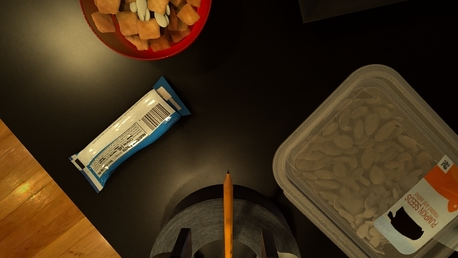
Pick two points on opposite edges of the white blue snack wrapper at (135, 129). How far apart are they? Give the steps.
Real size ≈ 14.1 cm
Edge pixels: (83, 174), (176, 94)
Size in the image = √((176 - 83)² + (174 - 94)²) = 123 px
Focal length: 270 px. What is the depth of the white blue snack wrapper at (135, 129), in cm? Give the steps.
Depth = focal length × real size / size in the image = 270 × 14.1 / 123 = 31.0 cm
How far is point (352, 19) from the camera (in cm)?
28.9
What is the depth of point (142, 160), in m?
0.30
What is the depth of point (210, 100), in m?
0.30
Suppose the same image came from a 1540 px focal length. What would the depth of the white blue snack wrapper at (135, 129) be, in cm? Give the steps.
Depth = focal length × real size / size in the image = 1540 × 14.1 / 123 = 176.5 cm
